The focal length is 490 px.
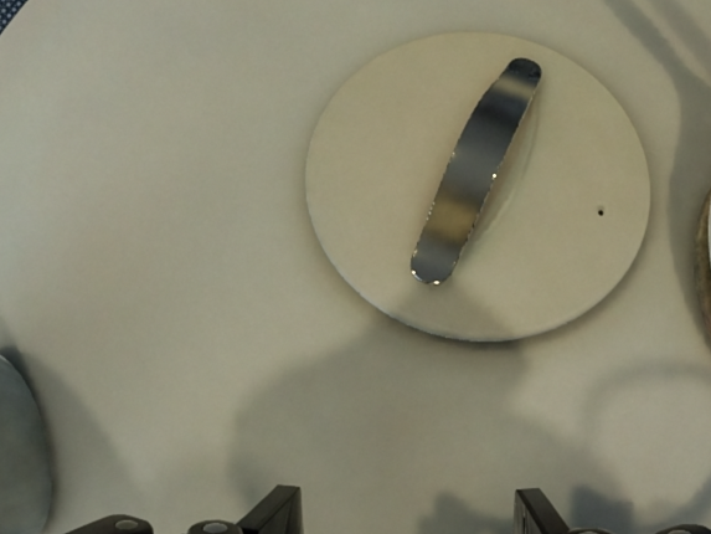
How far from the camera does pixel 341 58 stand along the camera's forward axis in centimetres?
32.3

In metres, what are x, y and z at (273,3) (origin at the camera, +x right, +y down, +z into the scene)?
(-0.071, -0.208, 0.353)

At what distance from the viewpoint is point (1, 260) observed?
12.88 inches

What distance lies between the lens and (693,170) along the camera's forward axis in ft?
0.848

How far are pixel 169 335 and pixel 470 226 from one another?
0.186 meters

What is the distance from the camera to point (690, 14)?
295mm

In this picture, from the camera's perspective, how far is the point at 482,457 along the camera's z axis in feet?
0.769

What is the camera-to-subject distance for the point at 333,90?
315mm

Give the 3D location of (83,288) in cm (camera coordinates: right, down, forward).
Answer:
(-18.7, 1.4, 30.4)

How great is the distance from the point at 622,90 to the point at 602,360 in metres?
0.184

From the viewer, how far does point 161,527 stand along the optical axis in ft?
0.819

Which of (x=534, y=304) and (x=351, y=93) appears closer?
(x=534, y=304)

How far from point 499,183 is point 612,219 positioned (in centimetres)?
6.6

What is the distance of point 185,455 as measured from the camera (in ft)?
0.854

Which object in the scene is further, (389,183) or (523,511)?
(389,183)

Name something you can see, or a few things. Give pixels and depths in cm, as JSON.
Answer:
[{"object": "cream round saucepan lid", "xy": [427, 186], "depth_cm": 26.2}]

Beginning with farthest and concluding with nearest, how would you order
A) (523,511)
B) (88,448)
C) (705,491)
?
(88,448), (705,491), (523,511)

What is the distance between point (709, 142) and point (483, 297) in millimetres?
198
